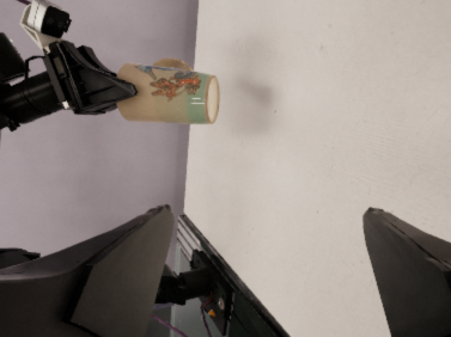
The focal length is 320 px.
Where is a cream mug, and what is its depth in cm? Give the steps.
Location: (158, 83)
Opposite edges: (137, 90), (220, 90)
Size in the image = 220 - 137 = 83 px
True size ≈ 12.7 cm
Depth = focal length × true size / size in the image = 320 × 12.7 / 83 = 49.0 cm
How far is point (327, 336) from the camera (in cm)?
44.2
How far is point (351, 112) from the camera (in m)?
0.393
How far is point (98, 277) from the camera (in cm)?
8.9
